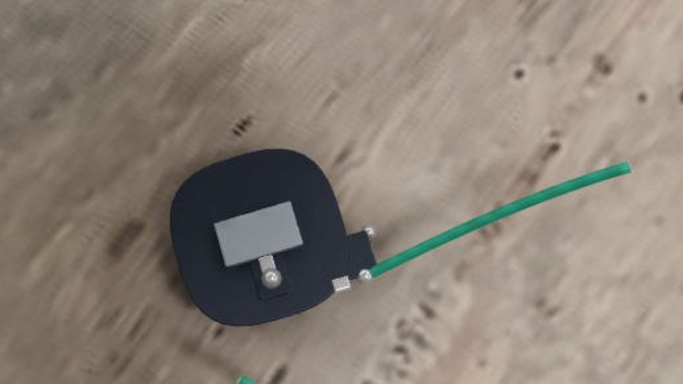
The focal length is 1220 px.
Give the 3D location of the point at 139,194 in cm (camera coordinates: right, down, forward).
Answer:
(-4.5, 0.1, 27.4)

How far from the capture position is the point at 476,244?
0.273m

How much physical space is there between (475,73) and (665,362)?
0.076 meters

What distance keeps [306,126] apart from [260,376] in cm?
5.7

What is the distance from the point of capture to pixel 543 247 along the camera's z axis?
274 millimetres

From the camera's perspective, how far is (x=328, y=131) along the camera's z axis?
0.278m

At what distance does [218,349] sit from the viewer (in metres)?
0.267

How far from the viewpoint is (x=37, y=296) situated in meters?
0.269

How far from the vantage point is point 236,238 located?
24.8 centimetres

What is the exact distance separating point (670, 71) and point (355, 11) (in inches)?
2.90

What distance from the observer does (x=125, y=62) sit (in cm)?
27.9

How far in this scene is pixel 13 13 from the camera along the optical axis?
0.922 feet

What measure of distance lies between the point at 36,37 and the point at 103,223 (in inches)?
1.85

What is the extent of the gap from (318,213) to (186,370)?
4.7cm

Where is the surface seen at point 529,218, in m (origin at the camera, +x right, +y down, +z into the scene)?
(0.042, 0.006, 0.275)

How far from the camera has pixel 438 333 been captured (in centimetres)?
26.9

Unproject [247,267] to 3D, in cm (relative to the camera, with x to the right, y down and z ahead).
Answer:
(-1.9, 1.5, 24.9)
